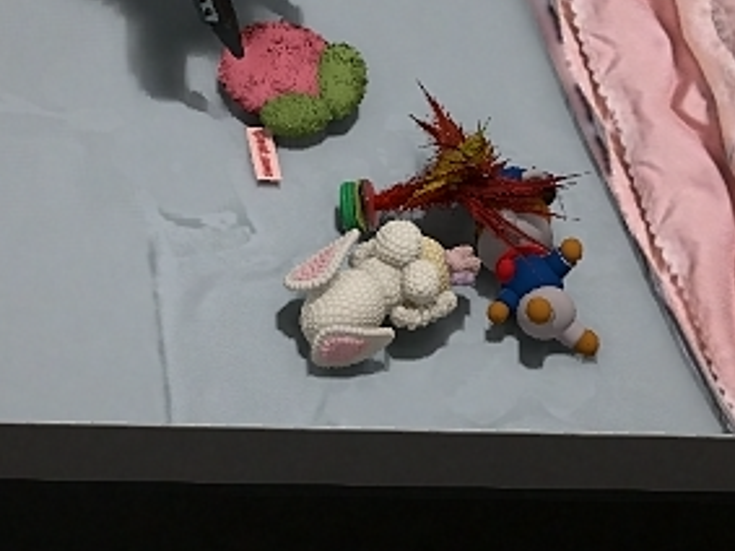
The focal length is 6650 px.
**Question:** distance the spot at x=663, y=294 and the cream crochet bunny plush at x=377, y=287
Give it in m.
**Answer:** 0.22 m

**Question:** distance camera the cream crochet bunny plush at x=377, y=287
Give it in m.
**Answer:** 4.30 m

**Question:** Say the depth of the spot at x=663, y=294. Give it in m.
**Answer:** 4.41 m

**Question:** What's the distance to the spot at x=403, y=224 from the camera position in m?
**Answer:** 4.31 m

